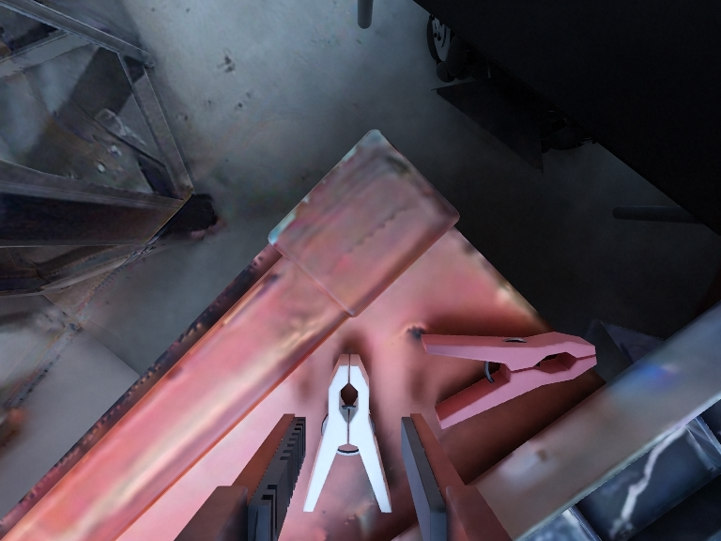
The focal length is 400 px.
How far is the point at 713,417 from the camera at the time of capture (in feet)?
0.441

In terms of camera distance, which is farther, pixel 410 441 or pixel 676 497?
pixel 676 497

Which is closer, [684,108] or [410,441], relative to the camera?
[410,441]

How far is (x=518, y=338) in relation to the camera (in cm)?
13.1

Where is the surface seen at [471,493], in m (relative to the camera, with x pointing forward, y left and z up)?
(0.073, -0.020, -0.040)

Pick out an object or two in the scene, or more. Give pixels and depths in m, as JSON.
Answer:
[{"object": "pink clothes peg", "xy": [519, 360], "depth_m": 0.127}, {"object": "white clothes peg", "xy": [334, 422], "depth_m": 0.130}]

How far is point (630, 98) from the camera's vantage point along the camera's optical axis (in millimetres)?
401

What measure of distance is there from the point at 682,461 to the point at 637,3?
0.437 meters

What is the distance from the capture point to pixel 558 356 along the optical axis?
13.6cm

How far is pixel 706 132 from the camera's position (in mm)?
407

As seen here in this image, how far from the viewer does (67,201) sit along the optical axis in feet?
1.436

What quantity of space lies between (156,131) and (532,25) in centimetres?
55.1

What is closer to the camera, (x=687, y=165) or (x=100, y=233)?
(x=687, y=165)

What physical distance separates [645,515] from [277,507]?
0.130m

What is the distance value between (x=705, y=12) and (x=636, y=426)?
0.477m

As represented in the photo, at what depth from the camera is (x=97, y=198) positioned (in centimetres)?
47.4

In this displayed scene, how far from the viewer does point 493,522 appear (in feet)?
0.209

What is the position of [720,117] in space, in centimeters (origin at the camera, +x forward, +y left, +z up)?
(40.5, -36.2, 15.3)
